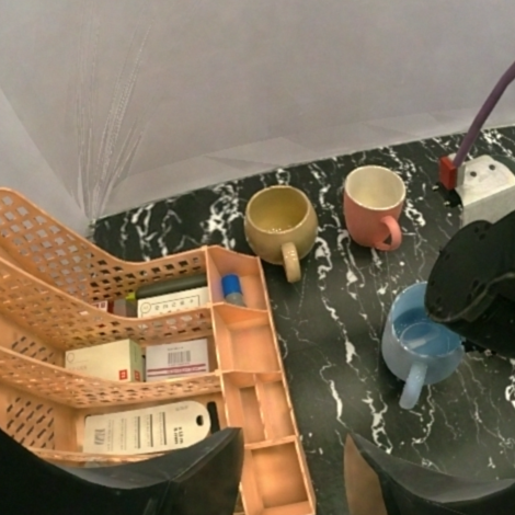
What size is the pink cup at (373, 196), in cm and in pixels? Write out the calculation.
Physical span: about 11.7 cm
Opposite edges: (369, 246), (377, 166)
Span in pixels = sqrt((377 - 369)^2 + (246 - 166)^2) = 80 px
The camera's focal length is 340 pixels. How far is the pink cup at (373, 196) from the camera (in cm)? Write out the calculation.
Distance = focal length * physical span / span in pixels = 340 * 11.7 / 80 = 49.7 cm
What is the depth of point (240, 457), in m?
0.104
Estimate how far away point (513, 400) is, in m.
0.355
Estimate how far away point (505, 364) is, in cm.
38.5
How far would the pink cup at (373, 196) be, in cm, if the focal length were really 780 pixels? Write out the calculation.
Distance = focal length * physical span / span in pixels = 780 * 11.7 / 80 = 114.1 cm
